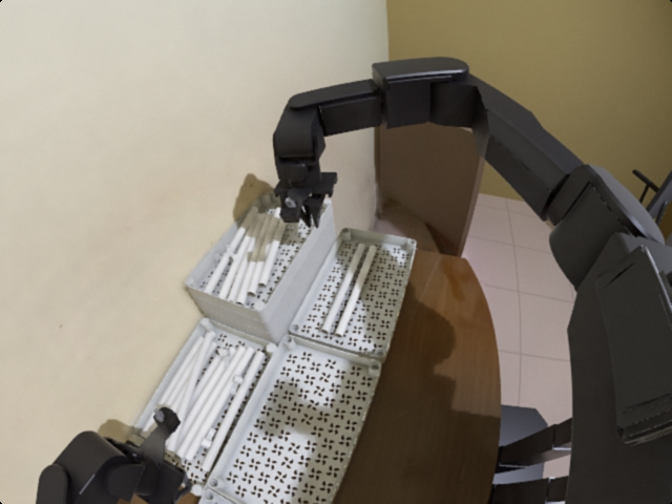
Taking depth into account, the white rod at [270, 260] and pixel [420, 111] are three hundred ninety-eight millimetres apart.
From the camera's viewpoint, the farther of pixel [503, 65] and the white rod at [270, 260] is pixel [503, 65].
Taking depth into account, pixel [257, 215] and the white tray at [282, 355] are three hundred thirty-nine millimetres apart.
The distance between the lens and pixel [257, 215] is six hundred eighty-seven millimetres.
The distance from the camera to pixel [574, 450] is one hundred thirty-five millimetres.
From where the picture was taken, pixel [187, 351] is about five hundred forty-five millimetres away.
